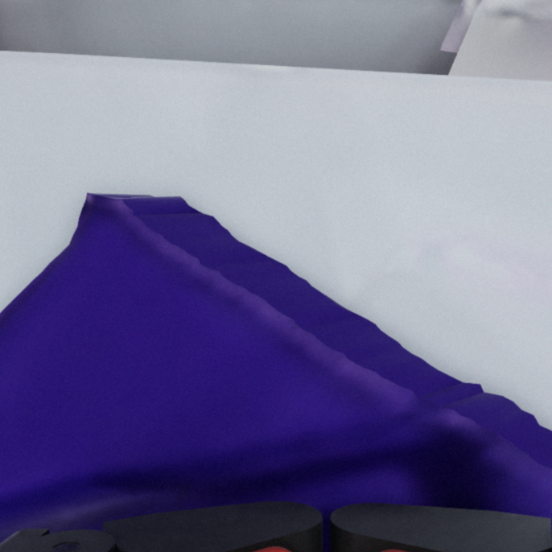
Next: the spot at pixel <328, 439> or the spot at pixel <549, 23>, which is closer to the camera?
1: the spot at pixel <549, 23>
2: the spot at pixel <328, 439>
2
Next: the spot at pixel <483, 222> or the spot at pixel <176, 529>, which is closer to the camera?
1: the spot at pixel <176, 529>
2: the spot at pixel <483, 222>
1
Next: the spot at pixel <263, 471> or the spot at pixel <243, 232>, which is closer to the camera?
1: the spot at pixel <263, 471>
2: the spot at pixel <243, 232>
1
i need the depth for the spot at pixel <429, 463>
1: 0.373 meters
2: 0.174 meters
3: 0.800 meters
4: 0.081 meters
2
